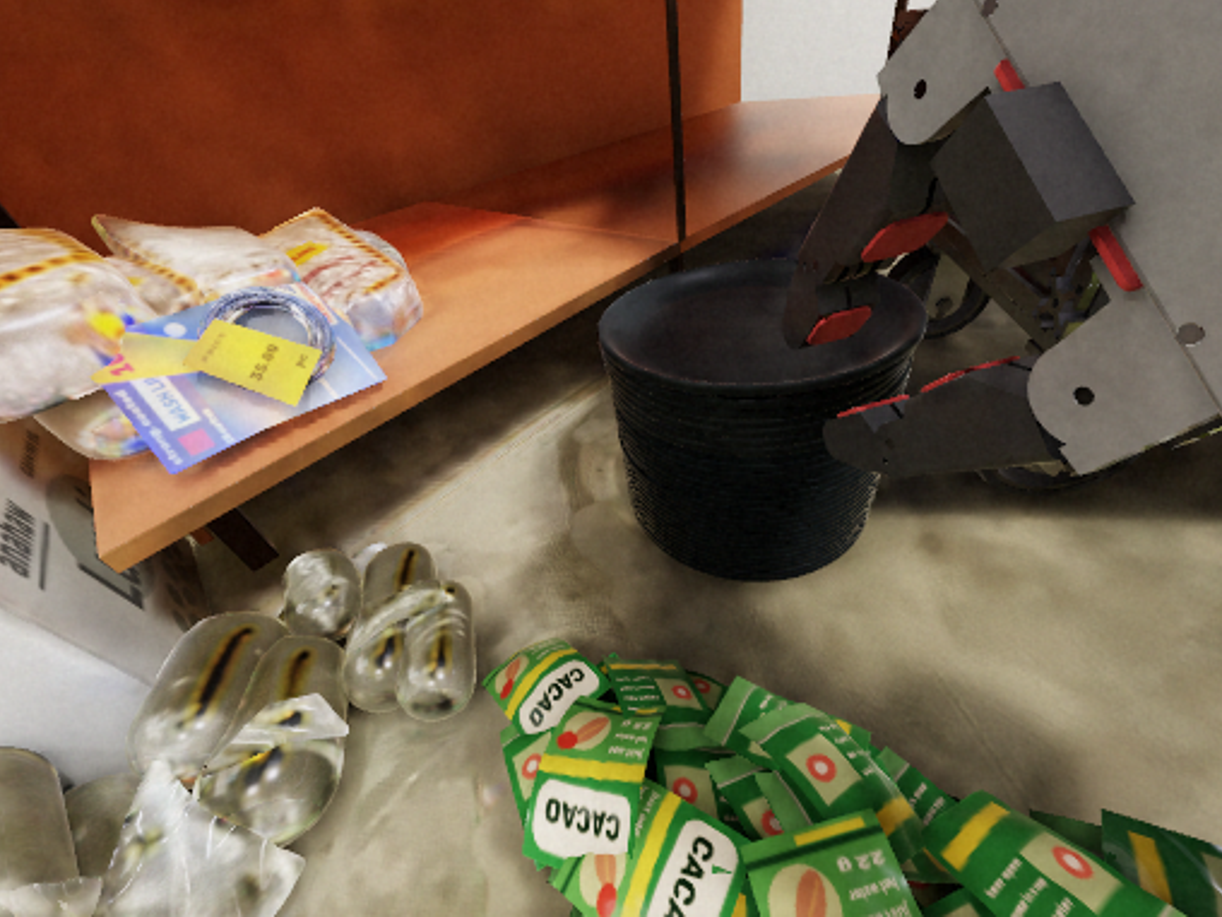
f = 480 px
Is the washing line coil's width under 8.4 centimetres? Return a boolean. False
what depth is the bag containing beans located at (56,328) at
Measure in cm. 32.3 centimetres
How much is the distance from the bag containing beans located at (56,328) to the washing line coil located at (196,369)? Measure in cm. 7.4 centimetres
